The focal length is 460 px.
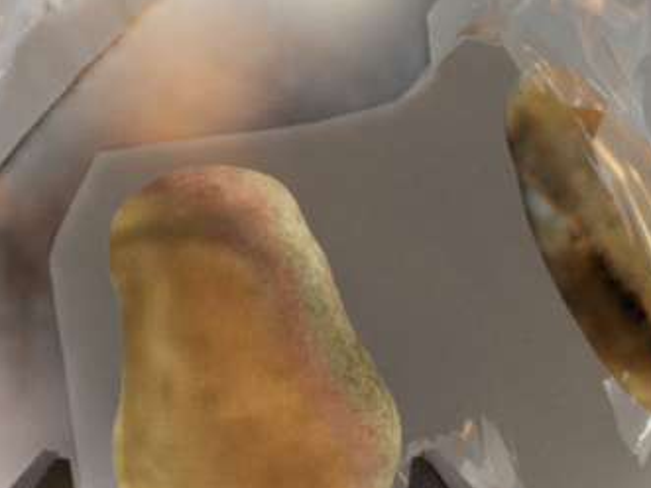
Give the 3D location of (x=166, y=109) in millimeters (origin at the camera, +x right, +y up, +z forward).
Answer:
(-51, 43, 137)

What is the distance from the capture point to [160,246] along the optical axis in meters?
0.09

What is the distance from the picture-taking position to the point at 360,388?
9.7 cm

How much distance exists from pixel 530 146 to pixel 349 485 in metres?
0.10

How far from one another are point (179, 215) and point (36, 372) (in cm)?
7.2

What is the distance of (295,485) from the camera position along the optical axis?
3.25 inches

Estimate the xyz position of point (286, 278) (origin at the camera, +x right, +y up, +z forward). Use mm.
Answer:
(-8, -7, 97)

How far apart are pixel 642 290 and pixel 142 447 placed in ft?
0.44

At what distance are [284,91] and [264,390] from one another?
0.10 meters

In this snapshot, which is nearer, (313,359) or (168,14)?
(313,359)

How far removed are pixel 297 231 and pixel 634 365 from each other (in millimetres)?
110

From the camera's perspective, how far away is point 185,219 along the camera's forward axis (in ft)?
0.31

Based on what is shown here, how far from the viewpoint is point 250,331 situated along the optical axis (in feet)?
0.29

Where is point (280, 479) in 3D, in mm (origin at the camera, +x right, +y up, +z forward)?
(-7, -46, 82)

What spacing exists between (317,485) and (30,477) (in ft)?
0.20

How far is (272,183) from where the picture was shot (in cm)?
10.8

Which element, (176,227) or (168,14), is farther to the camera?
(168,14)

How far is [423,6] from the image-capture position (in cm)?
15.9

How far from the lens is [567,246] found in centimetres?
12.3

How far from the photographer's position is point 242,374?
8.7 cm
